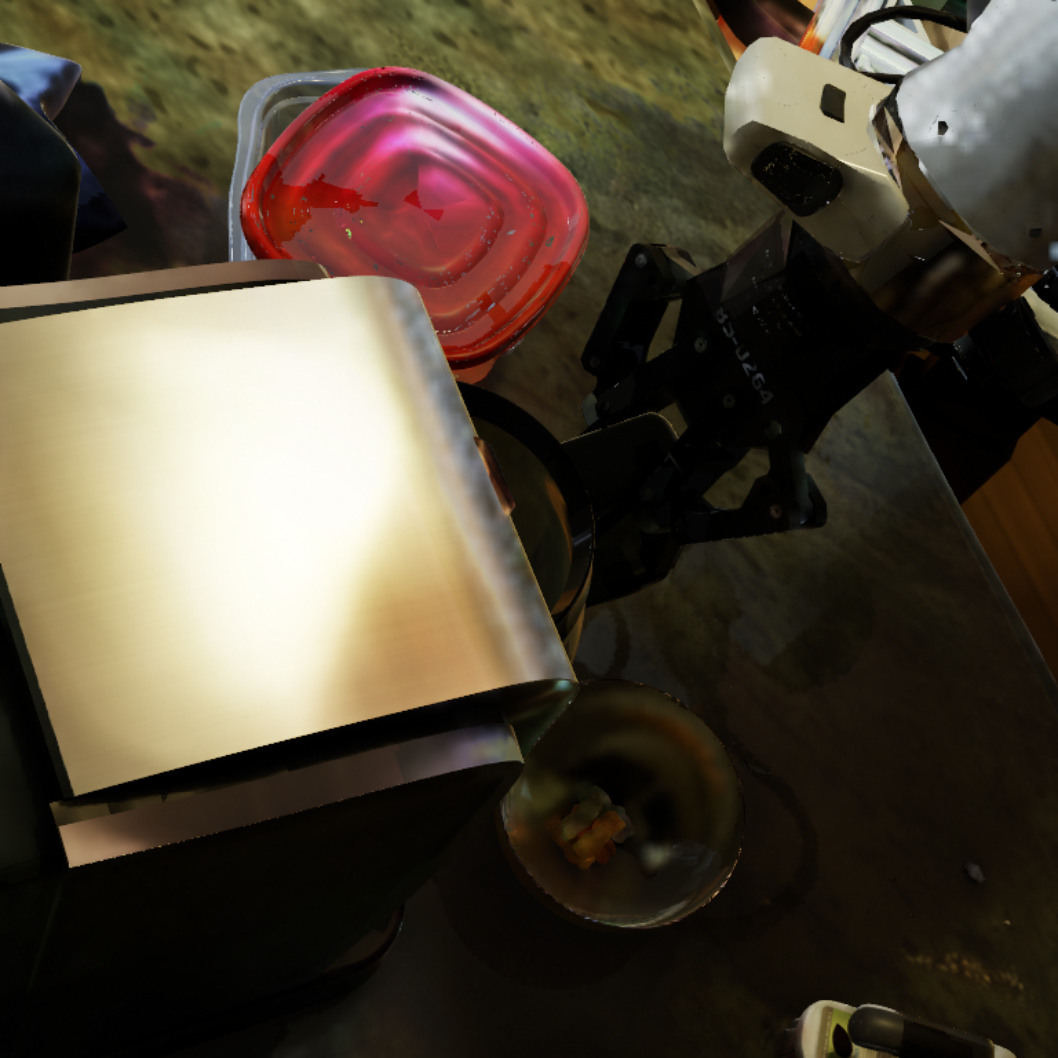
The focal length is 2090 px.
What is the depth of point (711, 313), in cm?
82.5
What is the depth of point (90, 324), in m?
0.652
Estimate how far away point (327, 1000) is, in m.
0.945
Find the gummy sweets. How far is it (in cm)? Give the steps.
Location: (602, 834)
Endpoints: (579, 855), (618, 816)
Apparent size = √((618 - 579)² + (855 - 816)²) = 55 px
Real size ≈ 2.7 cm
Distance from the camera = focal length · real size / apparent size = 2090 · 2.7 / 55 = 102.6 cm
